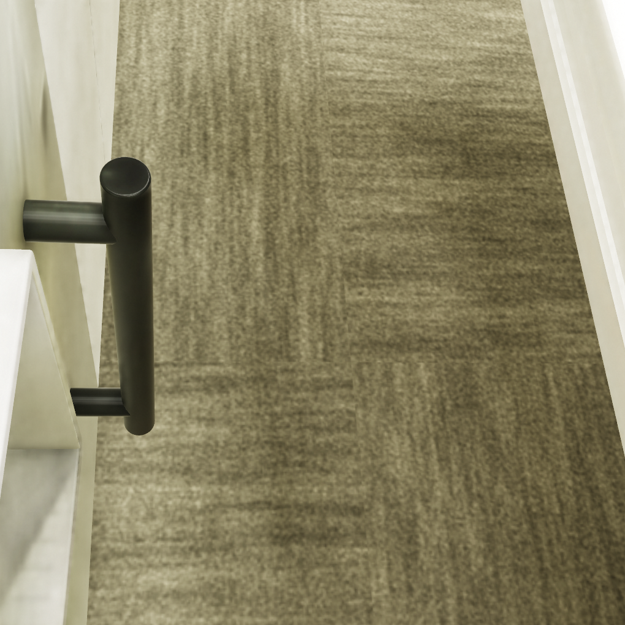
What's the length of the vector from the surface at (27, 350) to the surface at (134, 554)? Give it in inches. Answer in JSON.
Answer: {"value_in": 15.2}
Between the surface at (108, 204) and the surface at (499, 614), what's the distance? Give it in inches. Answer in JSON.
Answer: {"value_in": 18.3}
Work out whether the surface at (108, 204) or the surface at (499, 614) is the more distant one. Answer in JSON.
Answer: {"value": "surface at (499, 614)"}
the camera and the surface at (473, 623) more than 40 inches apart? Answer in JSON.
Answer: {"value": false}
